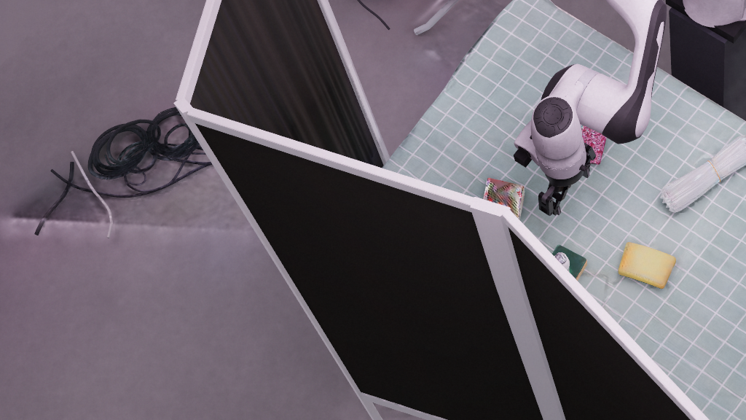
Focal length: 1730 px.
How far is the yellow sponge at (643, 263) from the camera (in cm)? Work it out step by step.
True size ≈ 10.0 cm
Edges: (622, 256), (670, 273)
Apparent size = √((670 - 622)² + (273 - 256)²) = 51 px
Distance from the camera = focal length · true size / apparent size = 1730 · 10.0 / 51 = 339.2 cm
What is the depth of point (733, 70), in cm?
376.3
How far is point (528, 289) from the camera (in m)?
2.717
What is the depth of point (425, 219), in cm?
262.4
